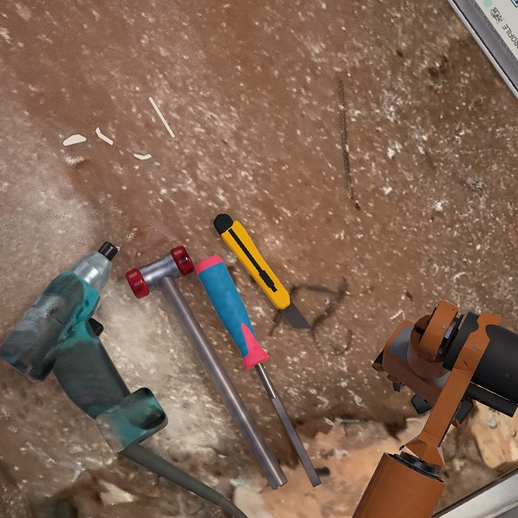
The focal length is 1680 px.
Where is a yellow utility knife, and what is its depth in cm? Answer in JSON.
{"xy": [261, 271], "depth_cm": 180.6}
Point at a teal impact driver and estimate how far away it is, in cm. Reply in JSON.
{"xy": [42, 344], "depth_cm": 176.3}
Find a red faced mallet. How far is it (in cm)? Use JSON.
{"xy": [139, 282], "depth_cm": 179.6}
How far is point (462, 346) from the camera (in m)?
1.40
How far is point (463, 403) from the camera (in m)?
1.67
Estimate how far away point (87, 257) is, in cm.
179.7
